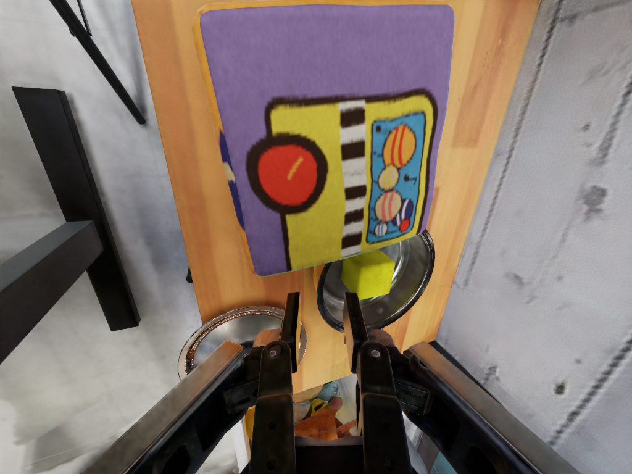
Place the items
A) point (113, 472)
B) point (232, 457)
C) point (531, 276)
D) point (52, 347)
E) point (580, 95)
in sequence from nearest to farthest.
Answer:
point (113, 472), point (580, 95), point (531, 276), point (52, 347), point (232, 457)

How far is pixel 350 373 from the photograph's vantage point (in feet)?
0.878

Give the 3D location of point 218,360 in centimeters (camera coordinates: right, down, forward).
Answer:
(-3.6, 4.6, 9.1)

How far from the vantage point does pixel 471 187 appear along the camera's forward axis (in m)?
0.219

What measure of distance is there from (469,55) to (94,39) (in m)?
0.694

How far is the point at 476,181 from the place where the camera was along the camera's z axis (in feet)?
0.715

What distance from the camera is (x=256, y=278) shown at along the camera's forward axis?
17.9 cm

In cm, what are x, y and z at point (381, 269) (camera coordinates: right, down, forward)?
(4.7, 2.3, 17.6)

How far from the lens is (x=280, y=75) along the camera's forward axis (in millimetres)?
65

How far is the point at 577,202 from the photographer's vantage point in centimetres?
16.5

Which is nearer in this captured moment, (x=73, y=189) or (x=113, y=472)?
(x=113, y=472)

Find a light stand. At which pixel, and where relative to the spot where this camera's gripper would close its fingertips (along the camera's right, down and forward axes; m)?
[79,29], offset (-0.356, -0.348, 0.220)

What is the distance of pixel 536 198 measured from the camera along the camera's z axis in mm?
187

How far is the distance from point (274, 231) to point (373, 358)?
63 mm

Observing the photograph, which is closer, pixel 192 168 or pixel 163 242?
pixel 192 168

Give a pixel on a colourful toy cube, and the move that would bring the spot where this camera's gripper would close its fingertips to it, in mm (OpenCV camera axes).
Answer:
(324,138), offset (-1, -69, -71)

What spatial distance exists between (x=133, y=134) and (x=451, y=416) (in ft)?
2.441

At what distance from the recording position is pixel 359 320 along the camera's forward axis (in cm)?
11.9

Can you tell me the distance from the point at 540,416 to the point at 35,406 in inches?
48.56
